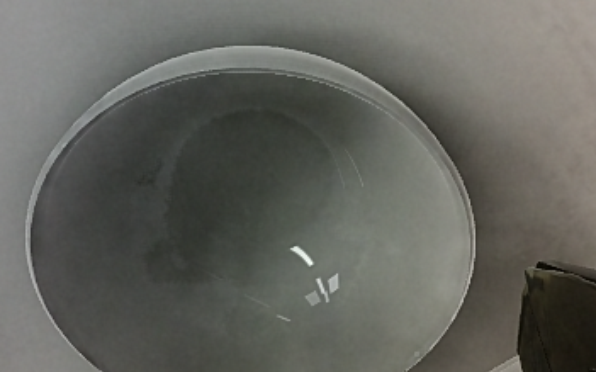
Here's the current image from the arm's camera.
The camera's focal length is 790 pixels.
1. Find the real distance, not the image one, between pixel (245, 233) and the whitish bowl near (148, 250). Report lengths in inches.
0.7
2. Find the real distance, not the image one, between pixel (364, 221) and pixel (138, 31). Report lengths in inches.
1.9
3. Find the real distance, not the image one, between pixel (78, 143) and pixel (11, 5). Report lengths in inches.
1.1
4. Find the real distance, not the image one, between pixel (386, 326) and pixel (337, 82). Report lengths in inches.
2.0
